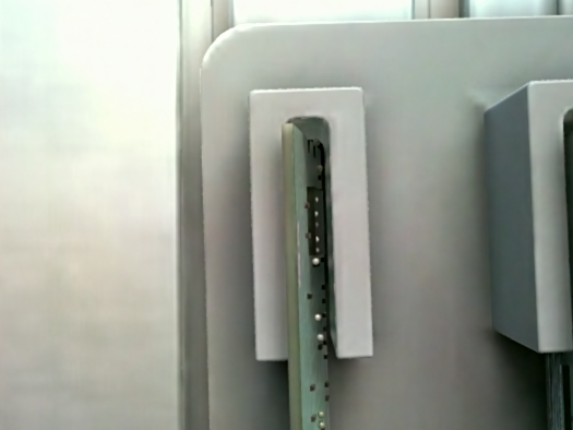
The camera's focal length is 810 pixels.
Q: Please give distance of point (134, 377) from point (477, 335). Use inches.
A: 2.2 inches
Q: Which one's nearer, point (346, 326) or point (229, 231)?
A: point (346, 326)
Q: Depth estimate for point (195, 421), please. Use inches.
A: 5.8 inches
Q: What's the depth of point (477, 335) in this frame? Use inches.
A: 5.0 inches
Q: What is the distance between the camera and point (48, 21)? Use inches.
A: 5.4 inches
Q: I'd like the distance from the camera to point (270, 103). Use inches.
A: 4.1 inches
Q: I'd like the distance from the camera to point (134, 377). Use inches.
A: 5.3 inches
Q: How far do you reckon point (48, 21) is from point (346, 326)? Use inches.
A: 2.9 inches
